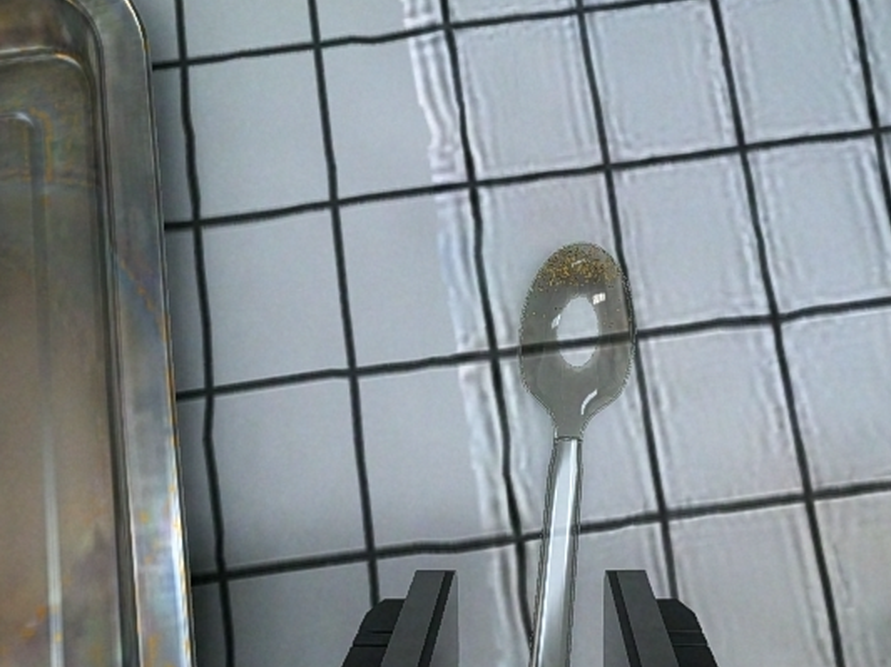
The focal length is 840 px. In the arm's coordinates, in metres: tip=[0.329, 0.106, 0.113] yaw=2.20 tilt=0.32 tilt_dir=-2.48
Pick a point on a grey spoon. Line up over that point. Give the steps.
Grey spoon: at (570, 266)
Going straight down, the gripper lands at: (534, 582)
Error right in the image ≈ 0.009 m
Error up in the image ≈ 0.082 m
Image right, in the arm's axes = (cos(yaw), sin(yaw)) = (cos(2.20), sin(2.20)) = (-0.589, 0.808)
Image up, in the arm's axes = (-sin(yaw), cos(yaw)) = (-0.808, -0.589)
Move = error right × image right + error up × image up = 0.009 × (-0.589, 0.808) + 0.082 × (-0.808, -0.589) = (-0.072, -0.041) m
New position = tip + move = (0.329, 0.106) + (-0.072, -0.041) = (0.257, 0.065) m
Length of the move = √((-0.072)² + (-0.041)²) = 0.083 m
Already lined up (within 0.02 m)? 0.083 ≥ 0.02, so no
